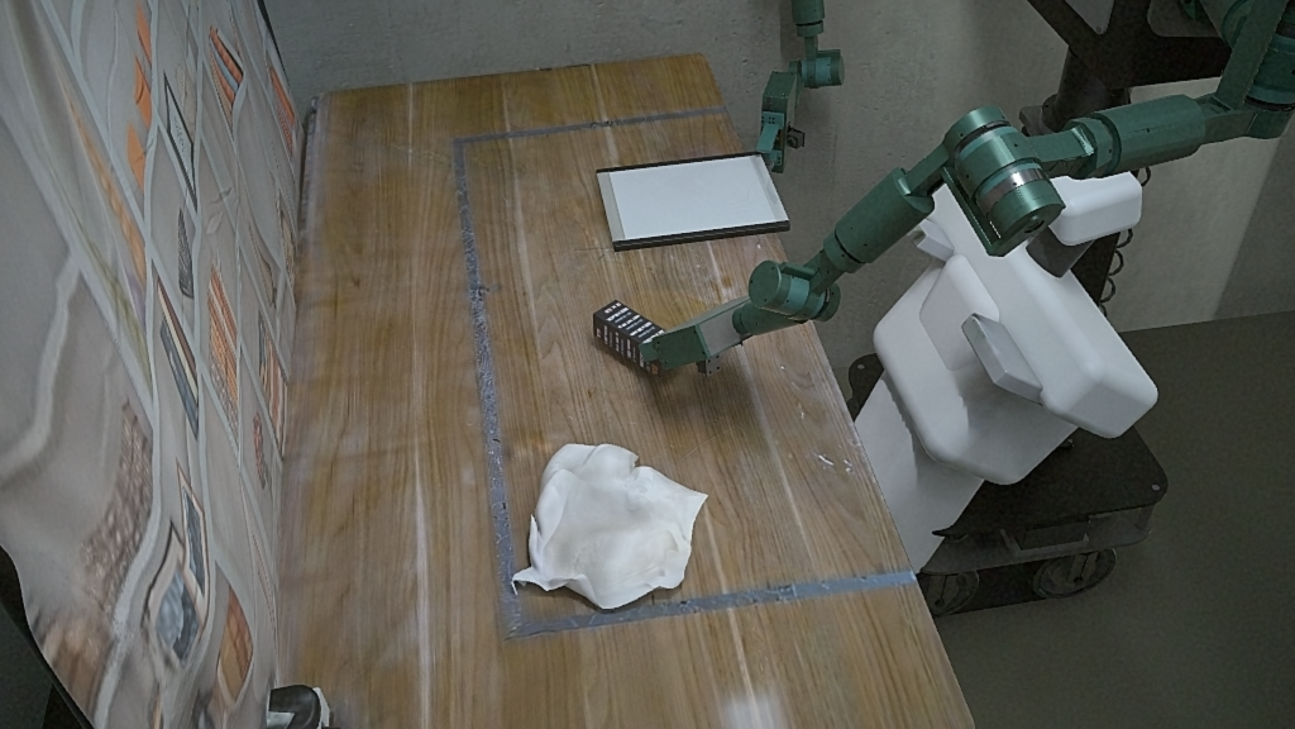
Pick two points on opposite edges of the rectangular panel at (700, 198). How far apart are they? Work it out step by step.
Actual span ~ 28.0 cm
Opposite edges: (604, 210), (776, 190)
Span in pixels = sqrt((776 - 604)**2 + (210 - 190)**2) = 173 px
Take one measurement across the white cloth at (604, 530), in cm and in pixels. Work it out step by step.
Actual span ~ 19.0 cm
Opposite edges: (534, 510), (689, 555)
Span in pixels = sqrt((689 - 534)**2 + (555 - 510)**2) = 161 px
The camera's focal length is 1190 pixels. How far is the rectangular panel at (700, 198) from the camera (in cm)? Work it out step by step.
Depth = focal length * actual span / span in pixels = 1190 * 28.0 / 173 = 192.6 cm
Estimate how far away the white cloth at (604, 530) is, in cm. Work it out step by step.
Depth = focal length * actual span / span in pixels = 1190 * 19.0 / 161 = 140.4 cm
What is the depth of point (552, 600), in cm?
135.3
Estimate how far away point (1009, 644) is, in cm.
230.2
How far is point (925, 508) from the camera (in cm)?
197.5
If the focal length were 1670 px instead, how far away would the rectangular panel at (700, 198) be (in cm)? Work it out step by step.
Depth = focal length * actual span / span in pixels = 1670 * 28.0 / 173 = 270.3 cm
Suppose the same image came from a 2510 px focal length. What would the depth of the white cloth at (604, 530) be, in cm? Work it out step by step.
Depth = focal length * actual span / span in pixels = 2510 * 19.0 / 161 = 296.2 cm
